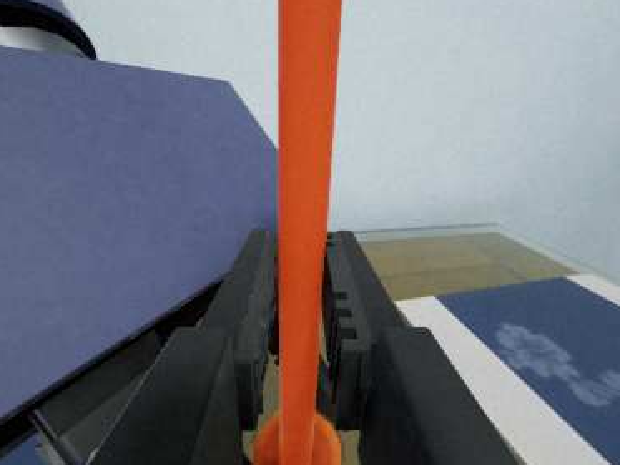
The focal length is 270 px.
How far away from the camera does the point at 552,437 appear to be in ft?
0.565

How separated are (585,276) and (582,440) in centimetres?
27.5

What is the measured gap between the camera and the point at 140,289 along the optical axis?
6.7 centimetres

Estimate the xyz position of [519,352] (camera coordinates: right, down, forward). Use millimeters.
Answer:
(181, 103, 233)

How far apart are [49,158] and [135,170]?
18 millimetres

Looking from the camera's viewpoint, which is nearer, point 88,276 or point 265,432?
point 88,276

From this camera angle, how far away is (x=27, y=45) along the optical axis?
0.274 feet

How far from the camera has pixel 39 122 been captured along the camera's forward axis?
2.76 inches

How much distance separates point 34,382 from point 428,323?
274 mm

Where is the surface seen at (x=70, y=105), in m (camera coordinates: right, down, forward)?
(-0.067, -0.036, 0.078)

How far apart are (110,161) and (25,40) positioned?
0.049 metres

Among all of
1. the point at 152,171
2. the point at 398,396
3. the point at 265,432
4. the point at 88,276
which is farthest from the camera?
the point at 265,432

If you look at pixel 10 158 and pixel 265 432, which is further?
pixel 265 432

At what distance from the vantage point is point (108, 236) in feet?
0.223

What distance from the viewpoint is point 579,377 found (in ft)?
0.700

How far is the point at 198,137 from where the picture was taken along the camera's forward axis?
10.6cm

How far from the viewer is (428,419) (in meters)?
0.022

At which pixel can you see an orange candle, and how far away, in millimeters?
(303,225), 56 millimeters
